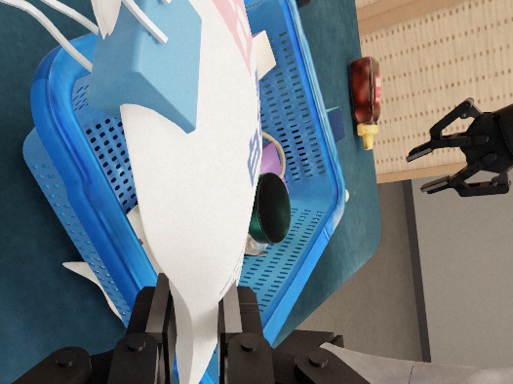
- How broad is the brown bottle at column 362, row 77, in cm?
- approx. 5.8 centimetres
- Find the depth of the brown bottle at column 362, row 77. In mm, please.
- approx. 861 millimetres
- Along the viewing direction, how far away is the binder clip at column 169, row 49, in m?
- approx. 0.084 metres
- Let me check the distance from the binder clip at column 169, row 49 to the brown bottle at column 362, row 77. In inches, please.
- approx. 34.9 inches
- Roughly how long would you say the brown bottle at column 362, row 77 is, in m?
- approx. 0.124 metres
